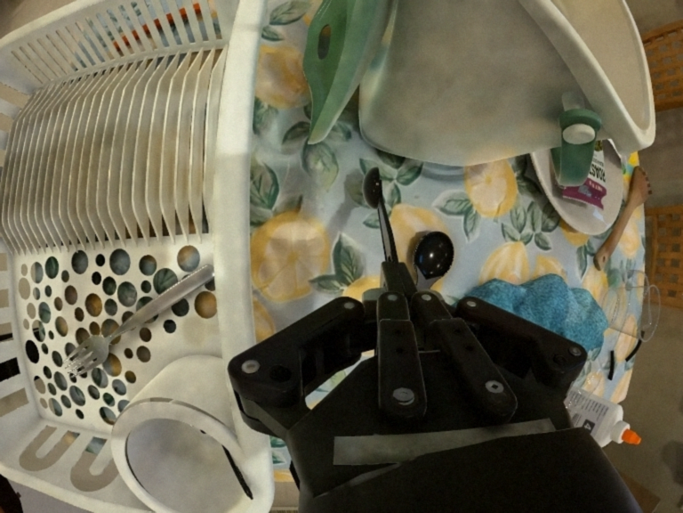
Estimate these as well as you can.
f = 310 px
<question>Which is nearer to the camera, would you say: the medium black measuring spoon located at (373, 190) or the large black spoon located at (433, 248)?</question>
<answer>the medium black measuring spoon</answer>
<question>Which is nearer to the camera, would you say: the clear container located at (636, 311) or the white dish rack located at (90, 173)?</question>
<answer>the white dish rack</answer>
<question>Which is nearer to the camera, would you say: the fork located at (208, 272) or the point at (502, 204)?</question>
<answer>the fork located at (208, 272)</answer>
